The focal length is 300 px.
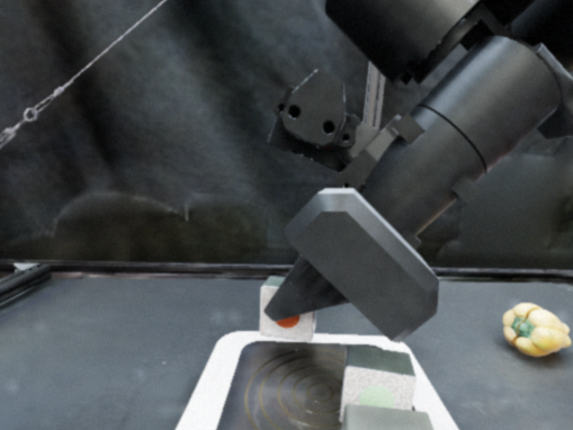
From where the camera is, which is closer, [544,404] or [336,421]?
[336,421]

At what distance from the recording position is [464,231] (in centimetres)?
49.6

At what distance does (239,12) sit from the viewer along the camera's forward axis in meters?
0.427

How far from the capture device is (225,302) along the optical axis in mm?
379

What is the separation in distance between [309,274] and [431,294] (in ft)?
0.289

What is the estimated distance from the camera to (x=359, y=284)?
10.2 centimetres

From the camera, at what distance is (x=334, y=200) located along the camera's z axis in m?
0.103

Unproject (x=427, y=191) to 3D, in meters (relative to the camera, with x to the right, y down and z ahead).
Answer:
(0.076, -0.011, 0.154)

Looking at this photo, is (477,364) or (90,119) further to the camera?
(90,119)

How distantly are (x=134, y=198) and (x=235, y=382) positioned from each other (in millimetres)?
342

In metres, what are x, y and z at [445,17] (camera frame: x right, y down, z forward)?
(0.076, -0.091, 0.141)

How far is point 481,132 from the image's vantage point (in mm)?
144

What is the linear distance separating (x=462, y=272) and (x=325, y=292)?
16.40 inches

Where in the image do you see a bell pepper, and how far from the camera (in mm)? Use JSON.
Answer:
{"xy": [543, 338], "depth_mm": 253}

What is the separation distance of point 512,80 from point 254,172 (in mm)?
354

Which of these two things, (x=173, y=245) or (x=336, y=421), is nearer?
(x=336, y=421)

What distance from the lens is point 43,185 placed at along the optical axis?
444mm

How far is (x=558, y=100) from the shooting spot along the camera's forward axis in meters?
0.142
